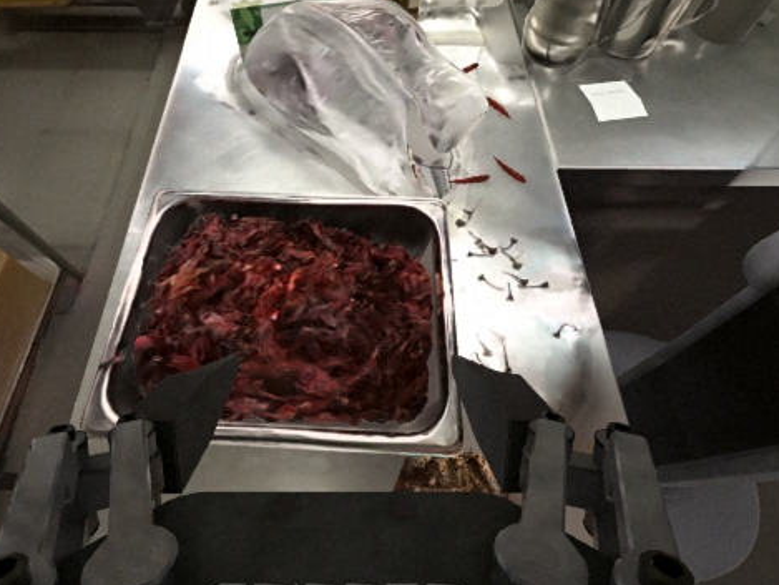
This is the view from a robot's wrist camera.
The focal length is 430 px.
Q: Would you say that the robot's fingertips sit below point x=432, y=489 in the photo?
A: No.
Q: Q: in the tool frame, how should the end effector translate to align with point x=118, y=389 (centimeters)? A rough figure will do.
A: Left by 21 cm / down by 12 cm.
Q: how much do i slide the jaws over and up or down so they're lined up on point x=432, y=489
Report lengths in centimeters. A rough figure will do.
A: Right by 8 cm / down by 23 cm.
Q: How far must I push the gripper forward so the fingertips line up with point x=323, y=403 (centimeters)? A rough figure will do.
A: 20 cm.
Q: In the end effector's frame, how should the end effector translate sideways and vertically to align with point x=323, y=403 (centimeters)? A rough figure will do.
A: Left by 2 cm / down by 13 cm.
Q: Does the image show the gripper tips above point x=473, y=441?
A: Yes.
